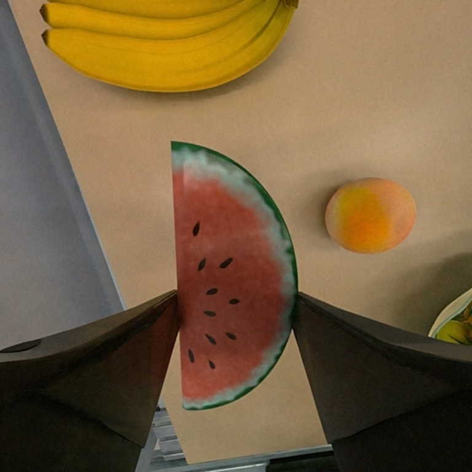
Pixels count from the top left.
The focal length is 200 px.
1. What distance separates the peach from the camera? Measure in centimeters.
I'd estimate 18.0 cm.
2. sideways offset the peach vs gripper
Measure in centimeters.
Looks like 10.6 cm to the right.
